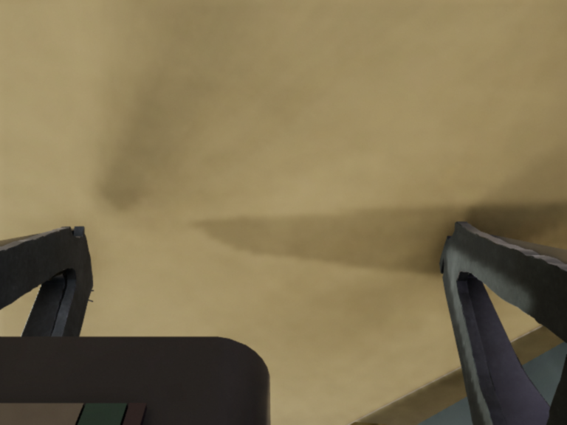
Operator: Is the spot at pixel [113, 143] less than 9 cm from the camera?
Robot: no
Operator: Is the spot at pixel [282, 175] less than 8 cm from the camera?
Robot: no
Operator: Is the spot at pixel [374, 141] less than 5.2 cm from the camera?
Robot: no
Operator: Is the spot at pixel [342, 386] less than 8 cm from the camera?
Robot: no
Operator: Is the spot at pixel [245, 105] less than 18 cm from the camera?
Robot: yes
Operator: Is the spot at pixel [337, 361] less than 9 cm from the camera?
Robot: no
